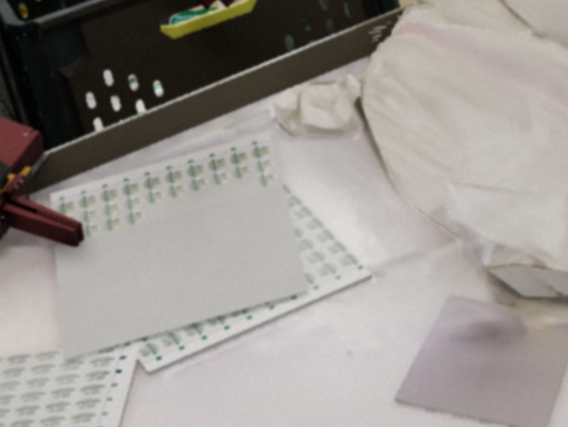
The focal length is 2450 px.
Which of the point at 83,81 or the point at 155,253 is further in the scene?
the point at 83,81

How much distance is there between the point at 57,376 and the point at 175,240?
19.9 cm

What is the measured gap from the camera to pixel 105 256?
7.146 feet

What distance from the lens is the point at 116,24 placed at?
242.0cm

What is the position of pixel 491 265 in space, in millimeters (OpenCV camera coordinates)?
(167, 42, 1978)

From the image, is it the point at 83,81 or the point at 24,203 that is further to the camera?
the point at 83,81

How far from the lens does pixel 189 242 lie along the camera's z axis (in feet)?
7.096

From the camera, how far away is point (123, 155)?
2.347 metres

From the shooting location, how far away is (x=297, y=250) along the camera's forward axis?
2.103 meters

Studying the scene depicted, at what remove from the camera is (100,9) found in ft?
7.898

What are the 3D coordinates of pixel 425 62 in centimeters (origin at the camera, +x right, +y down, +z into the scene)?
(13.1, -13.9, 226.7)

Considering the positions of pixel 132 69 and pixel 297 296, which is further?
pixel 132 69

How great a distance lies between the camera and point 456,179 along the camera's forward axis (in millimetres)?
2151

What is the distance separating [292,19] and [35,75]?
267 millimetres

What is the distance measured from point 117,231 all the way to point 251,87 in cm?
24.0

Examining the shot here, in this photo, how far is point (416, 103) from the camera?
7.360 ft

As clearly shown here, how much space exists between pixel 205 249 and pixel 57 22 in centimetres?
36.8
